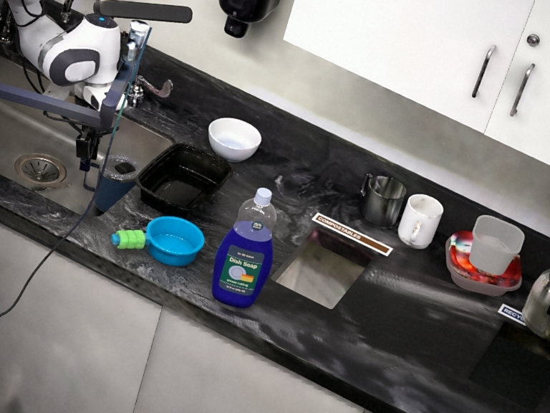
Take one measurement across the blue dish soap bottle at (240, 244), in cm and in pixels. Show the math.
Actual size ≈ 10.1 cm
Edge pixels: (222, 240), (272, 253)
Size in the image = sqrt((272 - 222)^2 + (253 - 240)^2) = 52 px
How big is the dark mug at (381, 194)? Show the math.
Actual size ≈ 11.3 cm
Edge pixels: (373, 224), (387, 176)
Size in the image = sqrt((387 - 373)^2 + (224 - 176)^2) = 50 px
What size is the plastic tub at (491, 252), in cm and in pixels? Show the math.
Actual size ≈ 11.9 cm
Edge pixels: (484, 271), (504, 221)
Size in the image = sqrt((504 - 484)^2 + (271 - 221)^2) = 54 px
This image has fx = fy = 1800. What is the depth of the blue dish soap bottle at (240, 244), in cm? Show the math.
Depth = focal length * actual size / size in the image = 1800 * 10.1 / 52 = 349.6 cm
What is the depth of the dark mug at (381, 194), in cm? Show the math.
Depth = focal length * actual size / size in the image = 1800 * 11.3 / 50 = 406.8 cm
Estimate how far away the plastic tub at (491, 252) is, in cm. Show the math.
Depth = focal length * actual size / size in the image = 1800 * 11.9 / 54 = 396.7 cm
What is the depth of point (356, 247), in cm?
382.0
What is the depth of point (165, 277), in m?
3.574
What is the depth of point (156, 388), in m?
3.686
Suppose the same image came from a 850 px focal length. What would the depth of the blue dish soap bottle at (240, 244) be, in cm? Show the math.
Depth = focal length * actual size / size in the image = 850 * 10.1 / 52 = 165.1 cm
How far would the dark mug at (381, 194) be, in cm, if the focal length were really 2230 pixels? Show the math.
Depth = focal length * actual size / size in the image = 2230 * 11.3 / 50 = 504.0 cm
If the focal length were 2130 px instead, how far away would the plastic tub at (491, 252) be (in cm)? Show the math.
Depth = focal length * actual size / size in the image = 2130 * 11.9 / 54 = 469.4 cm
